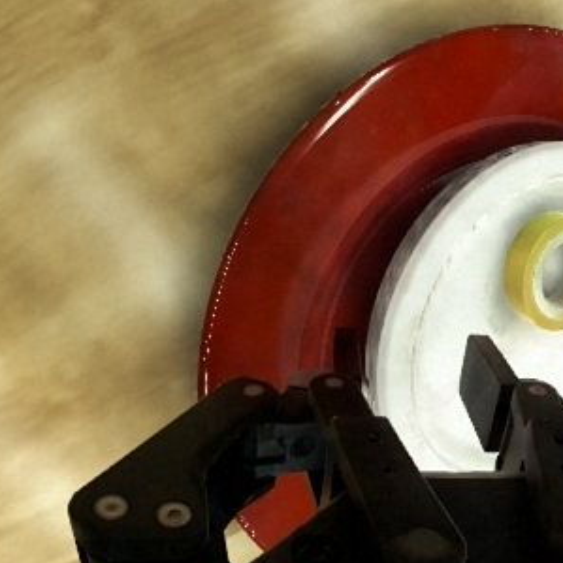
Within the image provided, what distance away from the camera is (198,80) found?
0.533ft

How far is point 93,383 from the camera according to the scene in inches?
7.18

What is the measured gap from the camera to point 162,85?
0.160 meters

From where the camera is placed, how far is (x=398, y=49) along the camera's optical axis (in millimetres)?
173

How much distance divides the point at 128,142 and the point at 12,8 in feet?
0.204

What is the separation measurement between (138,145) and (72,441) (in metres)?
0.112

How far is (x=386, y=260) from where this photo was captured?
190 millimetres

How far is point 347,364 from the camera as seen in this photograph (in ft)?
0.453

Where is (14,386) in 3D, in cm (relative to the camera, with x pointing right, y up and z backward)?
(-9.9, -3.9, -17.6)

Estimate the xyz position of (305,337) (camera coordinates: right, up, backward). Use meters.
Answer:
(0.008, -0.019, -0.179)

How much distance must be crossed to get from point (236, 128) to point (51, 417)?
124 millimetres

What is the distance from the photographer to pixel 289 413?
0.392 ft

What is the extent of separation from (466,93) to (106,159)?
0.396 ft

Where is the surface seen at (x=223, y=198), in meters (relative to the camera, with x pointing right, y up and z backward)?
(-0.020, 0.028, -0.175)

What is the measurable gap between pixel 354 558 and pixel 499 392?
0.074 m

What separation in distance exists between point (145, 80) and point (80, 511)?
13.2cm

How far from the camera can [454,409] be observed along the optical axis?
201 mm

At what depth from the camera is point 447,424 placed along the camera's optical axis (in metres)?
0.202
